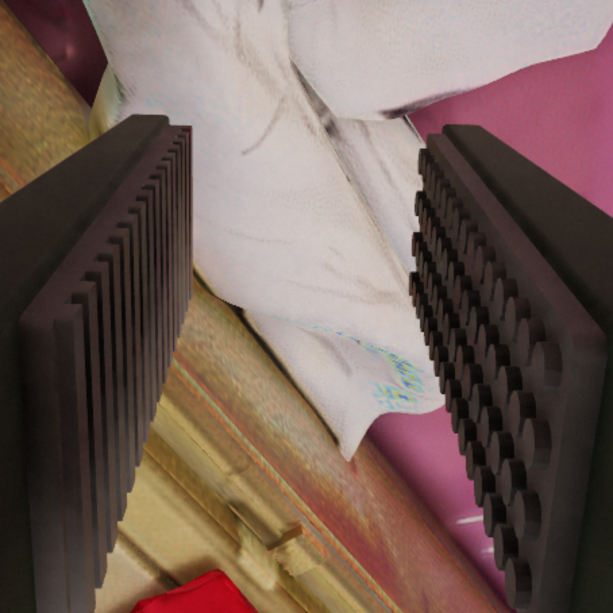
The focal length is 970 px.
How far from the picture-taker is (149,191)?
0.084m

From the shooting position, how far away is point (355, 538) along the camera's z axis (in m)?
0.233

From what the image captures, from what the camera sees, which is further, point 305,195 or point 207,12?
point 305,195

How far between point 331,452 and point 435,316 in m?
0.150

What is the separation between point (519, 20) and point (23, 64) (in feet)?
0.357

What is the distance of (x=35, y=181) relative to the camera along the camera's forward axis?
0.082m

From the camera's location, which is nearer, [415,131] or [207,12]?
[207,12]

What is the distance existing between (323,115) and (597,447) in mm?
167

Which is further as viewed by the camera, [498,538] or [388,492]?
[388,492]

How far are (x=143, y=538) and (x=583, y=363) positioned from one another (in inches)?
5.48

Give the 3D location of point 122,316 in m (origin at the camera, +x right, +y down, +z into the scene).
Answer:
(-0.014, 0.001, 0.073)

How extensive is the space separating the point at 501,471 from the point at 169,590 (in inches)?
5.27

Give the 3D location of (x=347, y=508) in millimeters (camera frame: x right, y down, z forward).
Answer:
(10, 50, 240)

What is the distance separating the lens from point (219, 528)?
0.599 ft

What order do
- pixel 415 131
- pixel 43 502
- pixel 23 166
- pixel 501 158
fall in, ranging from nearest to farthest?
1. pixel 43 502
2. pixel 501 158
3. pixel 23 166
4. pixel 415 131

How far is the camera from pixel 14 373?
0.177ft

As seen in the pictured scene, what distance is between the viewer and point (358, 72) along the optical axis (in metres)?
0.208

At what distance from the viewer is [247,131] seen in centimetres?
18.9

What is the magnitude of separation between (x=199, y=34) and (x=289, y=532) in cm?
10.0

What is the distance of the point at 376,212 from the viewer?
0.733 feet

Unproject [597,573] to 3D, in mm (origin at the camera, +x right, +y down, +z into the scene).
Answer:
(17, 15, 56)

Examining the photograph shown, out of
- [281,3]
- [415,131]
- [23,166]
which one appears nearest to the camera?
[23,166]

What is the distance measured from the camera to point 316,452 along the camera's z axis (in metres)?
0.240
